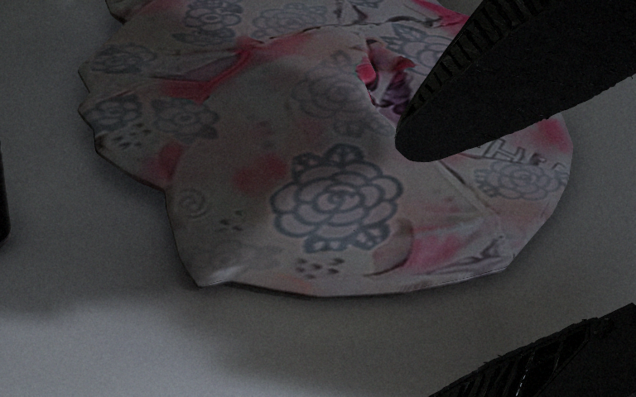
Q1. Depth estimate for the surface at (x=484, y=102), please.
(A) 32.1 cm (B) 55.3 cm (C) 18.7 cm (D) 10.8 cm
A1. (B)

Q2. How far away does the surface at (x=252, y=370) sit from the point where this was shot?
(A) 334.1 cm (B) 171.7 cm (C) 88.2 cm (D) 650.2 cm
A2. (C)

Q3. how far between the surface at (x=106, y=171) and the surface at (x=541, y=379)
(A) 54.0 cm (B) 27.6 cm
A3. (A)

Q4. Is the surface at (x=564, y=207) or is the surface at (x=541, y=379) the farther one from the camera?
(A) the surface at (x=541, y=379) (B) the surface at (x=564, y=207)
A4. (B)

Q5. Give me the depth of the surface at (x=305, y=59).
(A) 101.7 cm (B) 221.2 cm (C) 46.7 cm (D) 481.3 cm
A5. (A)

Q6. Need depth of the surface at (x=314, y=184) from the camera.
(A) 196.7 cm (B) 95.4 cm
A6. (B)

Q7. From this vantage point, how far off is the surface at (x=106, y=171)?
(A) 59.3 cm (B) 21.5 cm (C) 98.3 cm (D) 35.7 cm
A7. (C)

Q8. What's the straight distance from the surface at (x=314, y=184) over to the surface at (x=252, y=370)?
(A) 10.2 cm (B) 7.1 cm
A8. (A)

